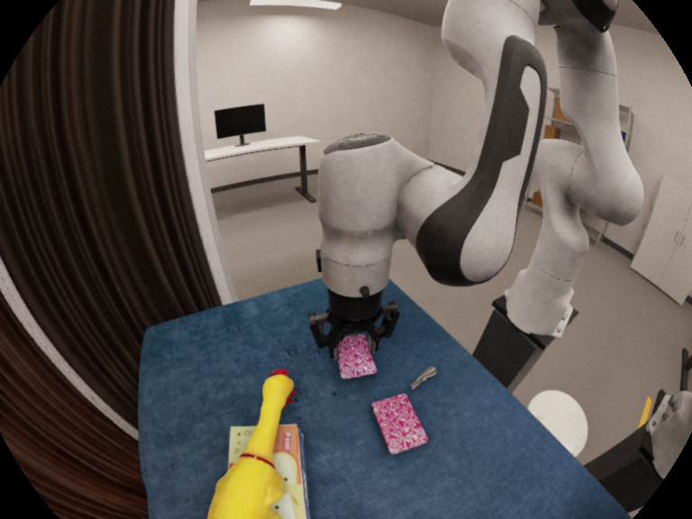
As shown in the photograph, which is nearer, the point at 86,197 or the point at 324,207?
the point at 324,207

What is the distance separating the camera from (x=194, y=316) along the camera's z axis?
0.53 m

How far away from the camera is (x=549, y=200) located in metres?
0.38

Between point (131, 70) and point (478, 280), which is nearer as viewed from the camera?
point (478, 280)

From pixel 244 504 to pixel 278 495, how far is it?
4.2cm

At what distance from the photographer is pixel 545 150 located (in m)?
0.37

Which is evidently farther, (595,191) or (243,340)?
(243,340)

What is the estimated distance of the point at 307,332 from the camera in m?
0.51

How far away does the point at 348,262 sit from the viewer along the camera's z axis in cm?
28.7

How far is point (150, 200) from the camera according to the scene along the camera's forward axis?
393 millimetres

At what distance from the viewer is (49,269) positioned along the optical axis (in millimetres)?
283

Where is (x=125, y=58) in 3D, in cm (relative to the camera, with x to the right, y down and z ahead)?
(-36.7, -33.6, 24.1)

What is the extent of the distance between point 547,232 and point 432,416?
386 mm

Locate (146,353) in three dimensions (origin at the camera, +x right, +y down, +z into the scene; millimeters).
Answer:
(-412, 194, 419)

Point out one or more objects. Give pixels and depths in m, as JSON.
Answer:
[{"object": "yellow rubber chicken", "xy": [257, 494], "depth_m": 0.181}]

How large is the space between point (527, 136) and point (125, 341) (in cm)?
77.9

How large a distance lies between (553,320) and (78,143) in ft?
3.15

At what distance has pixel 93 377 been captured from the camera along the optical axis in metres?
0.41
